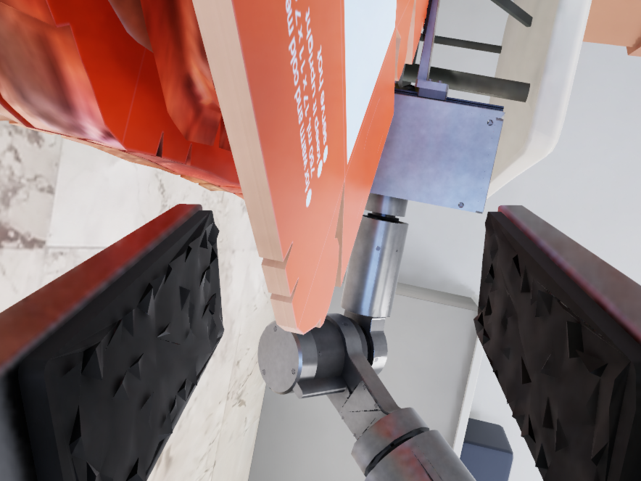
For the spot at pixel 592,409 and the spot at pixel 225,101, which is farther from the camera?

Of the pair the spot at pixel 592,409 and the spot at pixel 225,101, the one farther out is the spot at pixel 225,101.

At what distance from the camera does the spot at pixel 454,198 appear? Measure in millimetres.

The camera is separated from the spot at pixel 454,198 by 451 millimeters.

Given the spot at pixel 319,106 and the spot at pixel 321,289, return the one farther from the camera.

Depth comparison of the spot at pixel 319,106 and the spot at pixel 321,289: the farther is the spot at pixel 321,289.

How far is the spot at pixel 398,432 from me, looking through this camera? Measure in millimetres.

In camera coordinates, the spot at pixel 398,432 has a depth of 392 millimeters.

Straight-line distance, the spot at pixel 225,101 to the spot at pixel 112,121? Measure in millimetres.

The Euclidean distance from the spot at pixel 225,101 to the spot at pixel 112,121 measures 62 millimeters.

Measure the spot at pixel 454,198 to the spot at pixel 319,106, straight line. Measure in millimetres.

The spot at pixel 454,198 and the spot at pixel 319,106 sit about 291 millimeters from each other.

